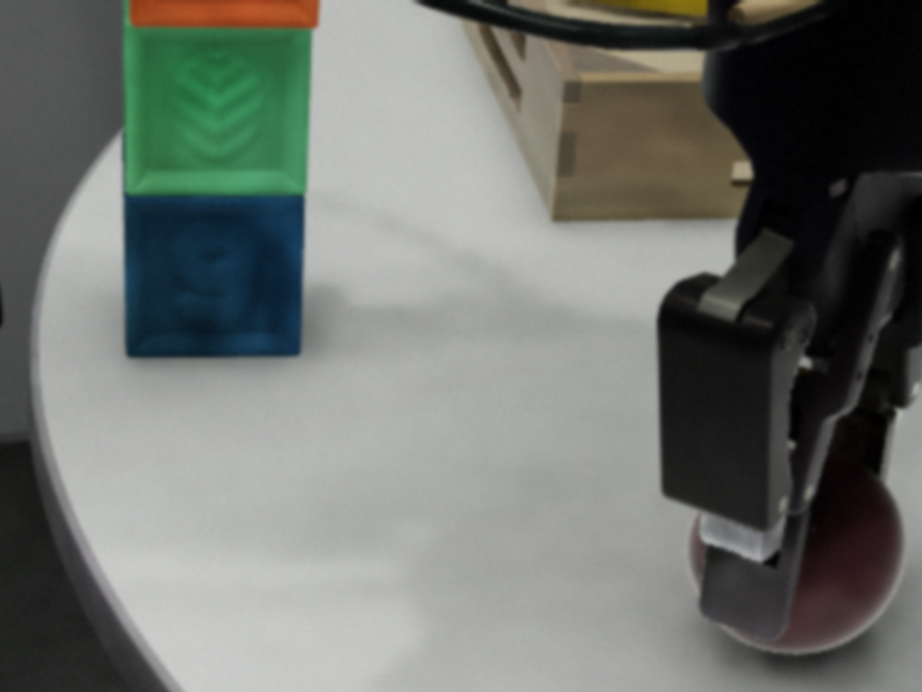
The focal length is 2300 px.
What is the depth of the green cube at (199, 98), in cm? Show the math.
True span ≈ 5.4 cm
Opposite edges: (124, 98), (311, 98)
Apparent span = 311 - 124 = 187 px
Depth = focal length * true span / apparent span = 2300 * 5.4 / 187 = 66.4 cm
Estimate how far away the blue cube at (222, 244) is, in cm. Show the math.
True span ≈ 5.4 cm
Opposite edges: (124, 244), (303, 244)
Apparent span = 303 - 124 = 179 px
Depth = focal length * true span / apparent span = 2300 * 5.4 / 179 = 69.4 cm
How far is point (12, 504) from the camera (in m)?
2.046
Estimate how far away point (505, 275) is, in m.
0.770
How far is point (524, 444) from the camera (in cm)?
67.2
